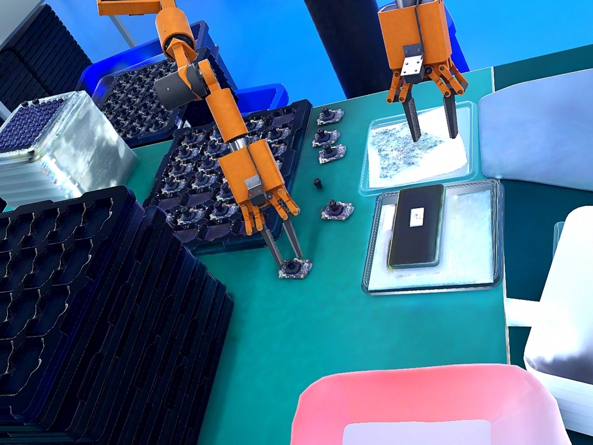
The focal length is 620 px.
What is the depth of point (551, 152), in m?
1.00
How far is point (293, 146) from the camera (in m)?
1.28
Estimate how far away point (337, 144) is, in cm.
124.9
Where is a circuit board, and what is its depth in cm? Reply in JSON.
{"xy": [291, 272], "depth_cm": 105.6}
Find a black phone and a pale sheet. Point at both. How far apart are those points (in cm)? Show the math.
Black phone: at (413, 255), depth ≈ 95.3 cm
Pale sheet: at (475, 244), depth ≈ 93.4 cm
Offset across the image ≈ 9.0 cm
Depth offset = 95.3 - 93.4 = 1.9 cm
Straight-line distance = sqrt(offset across the image^2 + depth offset^2) = sqrt(9.0^2 + 1.9^2) = 9.2 cm
